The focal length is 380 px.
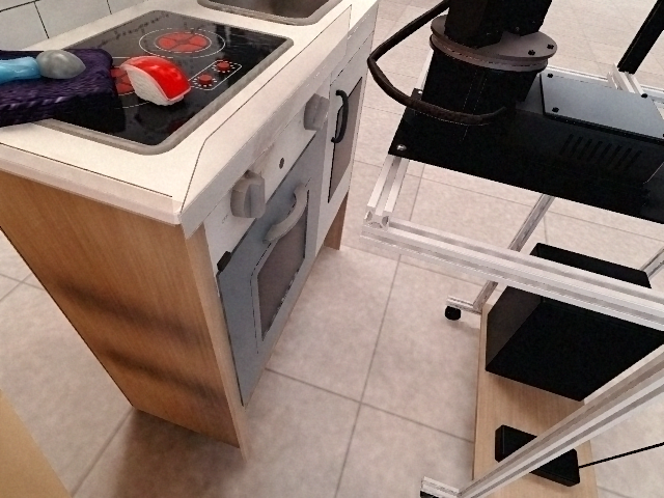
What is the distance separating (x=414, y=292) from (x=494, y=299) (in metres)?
0.232

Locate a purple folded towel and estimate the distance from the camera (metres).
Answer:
[77, 91], 0.306 metres

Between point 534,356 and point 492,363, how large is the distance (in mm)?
90

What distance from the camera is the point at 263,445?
78.6cm

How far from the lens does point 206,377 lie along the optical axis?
55.2 cm

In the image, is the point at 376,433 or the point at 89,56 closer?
the point at 89,56

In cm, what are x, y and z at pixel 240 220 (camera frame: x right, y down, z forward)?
(-9.0, -2.8, 37.6)

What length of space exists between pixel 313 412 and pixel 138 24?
29.79 inches

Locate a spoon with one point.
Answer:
(75, 66)

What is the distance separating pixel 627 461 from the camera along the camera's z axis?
2.730 ft

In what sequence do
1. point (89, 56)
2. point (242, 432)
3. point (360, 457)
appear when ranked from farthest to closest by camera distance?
point (360, 457)
point (242, 432)
point (89, 56)

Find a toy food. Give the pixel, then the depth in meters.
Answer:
(160,86), 0.318 meters

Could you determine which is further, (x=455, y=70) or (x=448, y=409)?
(x=448, y=409)

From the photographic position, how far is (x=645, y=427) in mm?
886

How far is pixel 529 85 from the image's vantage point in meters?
0.302

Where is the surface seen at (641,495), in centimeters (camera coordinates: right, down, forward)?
(63.5, 50.5, 78.9)

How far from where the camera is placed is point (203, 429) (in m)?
0.757

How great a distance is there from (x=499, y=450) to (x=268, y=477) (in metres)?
0.441

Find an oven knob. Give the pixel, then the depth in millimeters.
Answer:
(313, 121), 477 millimeters

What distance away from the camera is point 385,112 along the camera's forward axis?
180.9 cm

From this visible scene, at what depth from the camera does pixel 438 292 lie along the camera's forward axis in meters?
1.102
